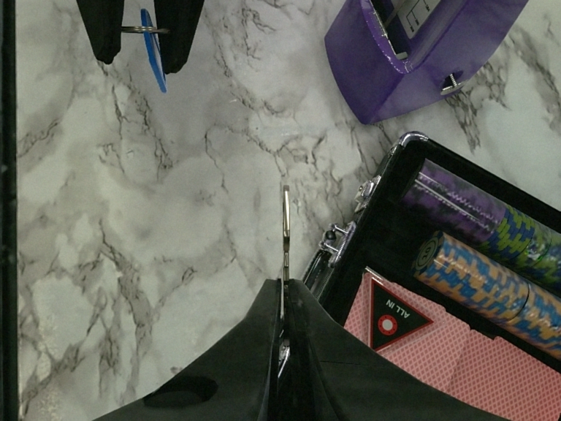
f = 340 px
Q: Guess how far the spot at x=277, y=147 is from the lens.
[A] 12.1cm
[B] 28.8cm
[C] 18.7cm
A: B
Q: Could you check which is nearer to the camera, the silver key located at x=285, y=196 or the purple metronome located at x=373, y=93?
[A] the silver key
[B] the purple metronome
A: A
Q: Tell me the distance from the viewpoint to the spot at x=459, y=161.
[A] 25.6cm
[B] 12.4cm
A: A
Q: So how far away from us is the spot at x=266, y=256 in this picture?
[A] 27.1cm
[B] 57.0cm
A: A
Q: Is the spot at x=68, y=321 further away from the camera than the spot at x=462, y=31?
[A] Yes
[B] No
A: A
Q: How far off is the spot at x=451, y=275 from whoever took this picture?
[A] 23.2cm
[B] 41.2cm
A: A
